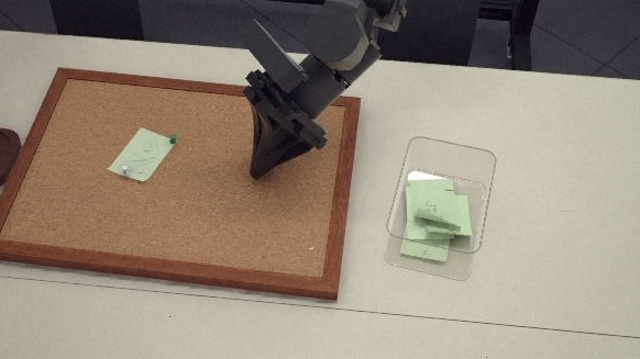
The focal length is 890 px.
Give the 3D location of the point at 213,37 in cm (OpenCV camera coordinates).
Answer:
(-28.7, -38.3, 238.3)

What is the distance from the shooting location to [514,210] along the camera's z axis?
1.039 meters

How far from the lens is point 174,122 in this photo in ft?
3.593

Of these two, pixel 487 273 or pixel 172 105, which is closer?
pixel 487 273

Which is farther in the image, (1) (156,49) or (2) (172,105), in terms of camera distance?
(1) (156,49)

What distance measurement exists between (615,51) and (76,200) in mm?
1785

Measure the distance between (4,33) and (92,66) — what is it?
0.148 m

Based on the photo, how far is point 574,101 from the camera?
3.801ft

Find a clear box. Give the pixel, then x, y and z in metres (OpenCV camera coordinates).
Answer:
(431, 165), at (0.133, -0.017, 1.061)

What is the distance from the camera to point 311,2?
2.346 m

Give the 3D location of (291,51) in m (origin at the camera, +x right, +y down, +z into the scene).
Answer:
(-0.075, -0.343, 2.358)

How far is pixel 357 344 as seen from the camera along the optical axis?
917mm

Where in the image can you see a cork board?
(35,206)

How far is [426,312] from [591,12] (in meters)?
1.784

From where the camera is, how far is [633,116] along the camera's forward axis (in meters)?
1.143

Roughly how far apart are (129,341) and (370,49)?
1.307 feet

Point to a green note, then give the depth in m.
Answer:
(143,165), 1.046 m

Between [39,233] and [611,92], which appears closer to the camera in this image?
[39,233]

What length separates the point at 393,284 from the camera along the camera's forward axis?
966 mm

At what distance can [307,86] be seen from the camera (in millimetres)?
956
